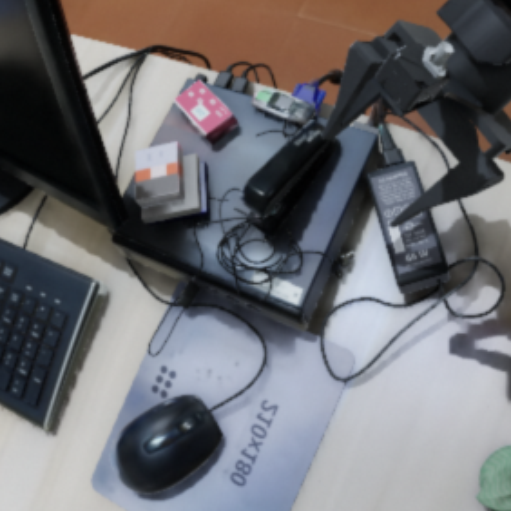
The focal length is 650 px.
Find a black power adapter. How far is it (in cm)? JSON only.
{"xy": [421, 258], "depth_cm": 53.5}
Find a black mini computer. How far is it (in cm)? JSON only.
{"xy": [232, 153], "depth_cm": 57.7}
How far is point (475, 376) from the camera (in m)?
0.527
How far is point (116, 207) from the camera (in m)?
0.509
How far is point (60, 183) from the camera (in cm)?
52.6
